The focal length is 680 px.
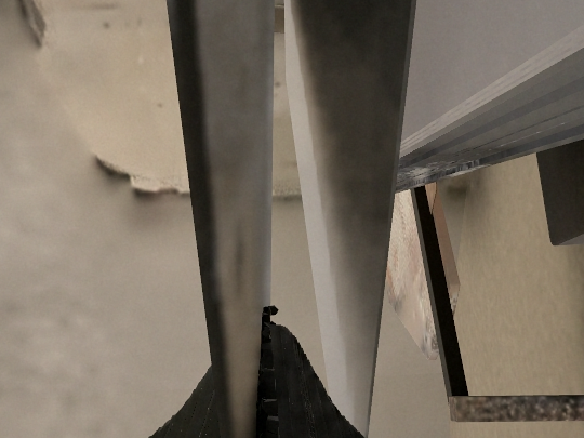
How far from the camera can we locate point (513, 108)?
9.9cm

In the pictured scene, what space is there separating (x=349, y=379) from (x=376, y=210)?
0.081m

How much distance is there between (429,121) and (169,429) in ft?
0.188

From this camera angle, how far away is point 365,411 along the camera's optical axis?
0.581 ft

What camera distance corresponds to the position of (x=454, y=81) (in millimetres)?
87

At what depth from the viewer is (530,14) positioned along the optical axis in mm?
63

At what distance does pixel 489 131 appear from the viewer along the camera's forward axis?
0.115 metres

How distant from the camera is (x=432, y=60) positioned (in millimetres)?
97

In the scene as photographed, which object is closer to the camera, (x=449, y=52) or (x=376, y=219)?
(x=449, y=52)

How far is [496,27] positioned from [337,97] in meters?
0.124

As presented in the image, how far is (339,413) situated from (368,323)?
0.287ft

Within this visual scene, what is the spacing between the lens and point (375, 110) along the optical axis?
0.445ft

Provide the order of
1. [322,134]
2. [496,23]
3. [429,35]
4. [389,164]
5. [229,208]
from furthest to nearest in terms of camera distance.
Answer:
[322,134], [389,164], [429,35], [496,23], [229,208]

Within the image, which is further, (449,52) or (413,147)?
(413,147)

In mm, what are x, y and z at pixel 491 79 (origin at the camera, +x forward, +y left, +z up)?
(74, -22, 15)

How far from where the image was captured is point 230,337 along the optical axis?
1.35 inches

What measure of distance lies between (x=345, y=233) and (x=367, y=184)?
0.045 meters

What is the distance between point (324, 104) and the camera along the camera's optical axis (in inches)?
9.01

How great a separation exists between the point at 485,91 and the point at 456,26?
12mm

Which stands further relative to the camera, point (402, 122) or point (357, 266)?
point (357, 266)

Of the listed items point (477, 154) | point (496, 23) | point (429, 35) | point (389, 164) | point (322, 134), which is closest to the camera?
point (496, 23)

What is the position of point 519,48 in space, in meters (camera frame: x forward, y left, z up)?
(0.066, -0.022, 0.017)

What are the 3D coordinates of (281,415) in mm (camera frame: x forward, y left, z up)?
(76, 1, -22)
